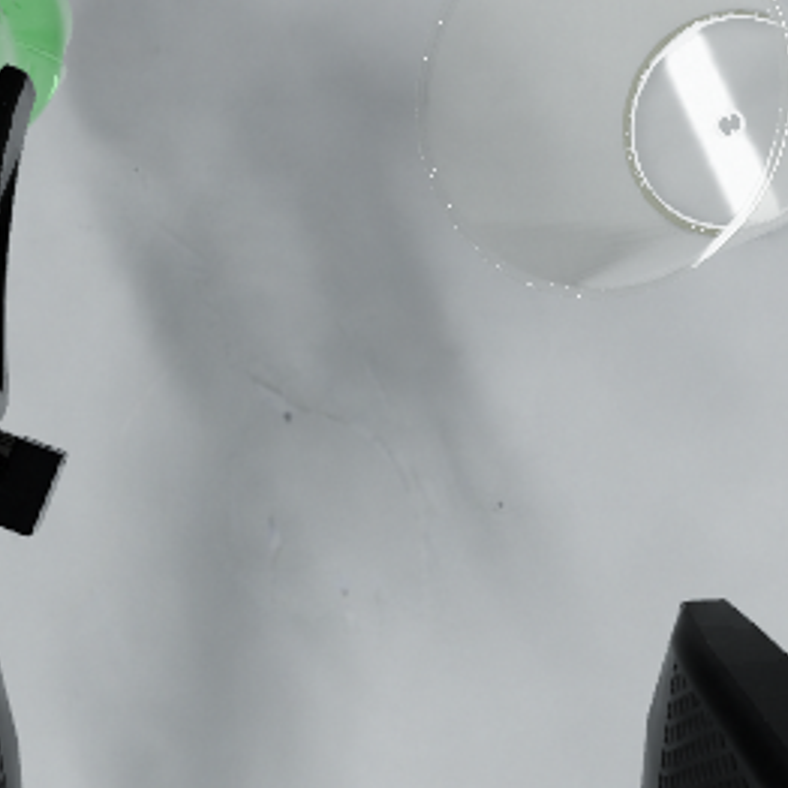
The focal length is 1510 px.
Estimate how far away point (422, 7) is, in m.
0.403
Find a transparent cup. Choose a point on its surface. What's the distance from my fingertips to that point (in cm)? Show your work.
Where the fingertips would meet: pixel (335, 719), depth ≈ 12.1 cm
Transparent cup: pixel (687, 91), depth ≈ 36.9 cm
Forward = object depth − fingertip depth = 36.9 − 12.1 = 24.8 cm
Right of the fingertips ≈ 7.9 cm
Down from the fingertips ≈ -10.8 cm
Distance = √(forward² + right² + down²) = √(24.8² + 7.9² + (-10.8)²) = 28.2 cm
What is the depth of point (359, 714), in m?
0.442
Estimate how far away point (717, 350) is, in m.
0.376
